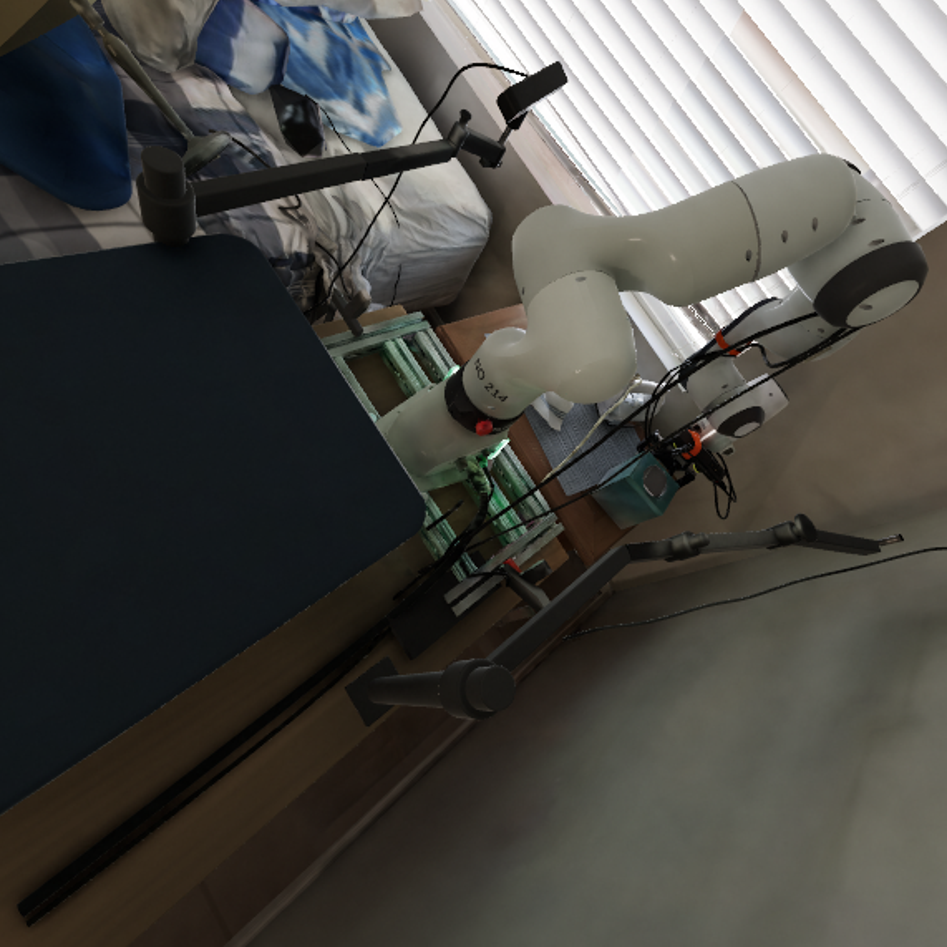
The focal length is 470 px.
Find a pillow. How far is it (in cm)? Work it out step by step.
Location: (237, 24)
Edges: (224, 80), (267, 15)
Apparent size = √((267 - 224)² + (80 - 15)²) = 78 px
Real size ≈ 16.9 cm
Distance from the camera = focal length × real size / apparent size = 470 × 16.9 / 78 = 101.8 cm
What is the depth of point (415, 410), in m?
0.726
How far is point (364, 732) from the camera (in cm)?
63.0
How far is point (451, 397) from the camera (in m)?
0.708
